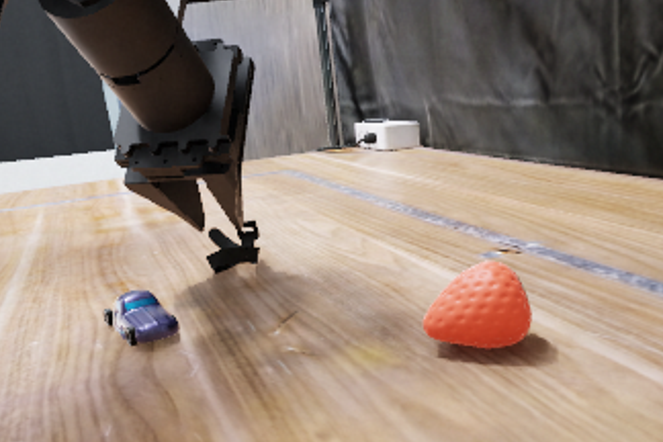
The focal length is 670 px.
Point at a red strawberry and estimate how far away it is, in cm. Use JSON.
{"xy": [481, 316], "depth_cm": 30.7}
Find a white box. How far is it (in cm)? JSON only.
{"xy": [375, 131], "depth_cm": 119.5}
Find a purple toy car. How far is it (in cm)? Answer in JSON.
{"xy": [134, 318], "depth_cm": 38.4}
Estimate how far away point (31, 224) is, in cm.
79.5
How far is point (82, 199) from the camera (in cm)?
95.4
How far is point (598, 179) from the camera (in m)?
0.74
